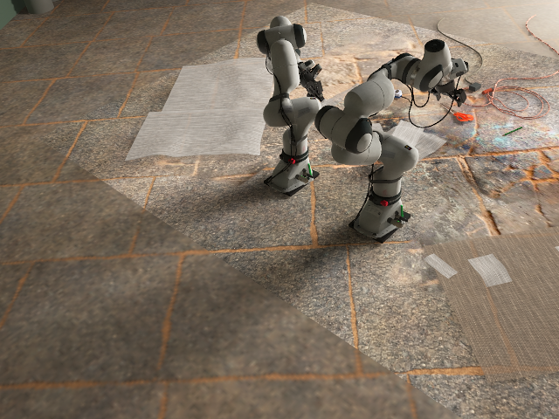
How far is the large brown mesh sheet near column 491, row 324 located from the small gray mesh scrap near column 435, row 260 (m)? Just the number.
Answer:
0.33
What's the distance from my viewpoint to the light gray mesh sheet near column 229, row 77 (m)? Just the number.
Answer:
3.43
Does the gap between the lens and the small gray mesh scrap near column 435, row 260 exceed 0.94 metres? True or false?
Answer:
true
